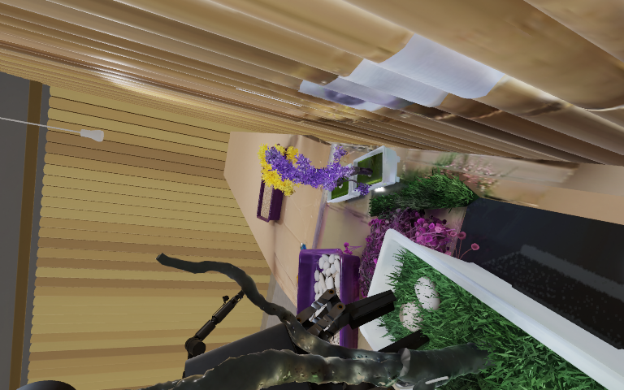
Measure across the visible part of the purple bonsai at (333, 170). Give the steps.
True size ≈ 21.2 cm
Opposite edges: (274, 170), (397, 170)
Size in the image = 397 − 274 = 123 px
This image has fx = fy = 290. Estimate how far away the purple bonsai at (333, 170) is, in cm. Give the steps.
Distance from the camera = focal length × true size / size in the image = 290 × 21.2 / 123 = 50.0 cm
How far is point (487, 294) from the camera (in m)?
0.217
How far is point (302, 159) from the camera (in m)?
0.444
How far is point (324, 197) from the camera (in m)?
0.799
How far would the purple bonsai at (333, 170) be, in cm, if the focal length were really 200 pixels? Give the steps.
Distance from the camera = focal length × true size / size in the image = 200 × 21.2 / 123 = 34.5 cm
